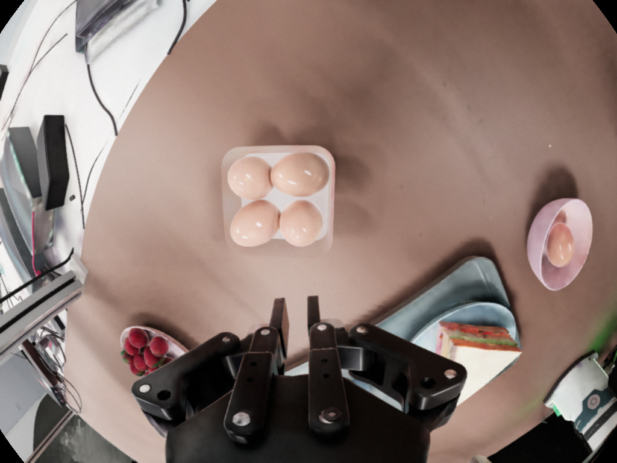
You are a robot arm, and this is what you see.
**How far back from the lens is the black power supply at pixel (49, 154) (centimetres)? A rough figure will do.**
23 cm.

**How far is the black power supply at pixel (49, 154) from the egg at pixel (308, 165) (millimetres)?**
403 mm.

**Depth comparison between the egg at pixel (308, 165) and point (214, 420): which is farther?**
The egg at pixel (308, 165).

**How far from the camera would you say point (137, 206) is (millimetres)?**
273 mm.

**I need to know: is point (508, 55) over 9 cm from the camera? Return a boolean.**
True

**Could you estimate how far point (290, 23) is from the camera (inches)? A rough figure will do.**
8 in.

